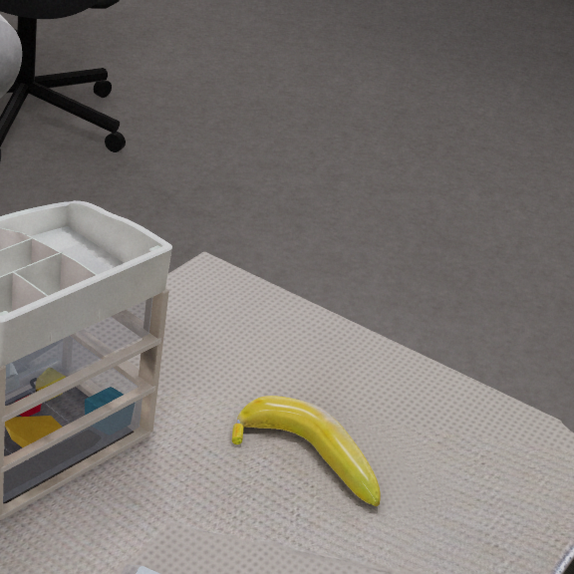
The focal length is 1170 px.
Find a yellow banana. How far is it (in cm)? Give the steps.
Pixel: (270, 415)
Edge pixels: (253, 399), (374, 474)
Apparent size = √((374 − 253)² + (474 − 399)²) = 142 px
Physical size ≈ 15.7 cm
Distance from the camera = focal length × physical size / apparent size = 1170 × 15.7 / 142 = 129.4 cm
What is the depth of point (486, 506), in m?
1.217
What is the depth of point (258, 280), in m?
1.527
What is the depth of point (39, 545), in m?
1.103
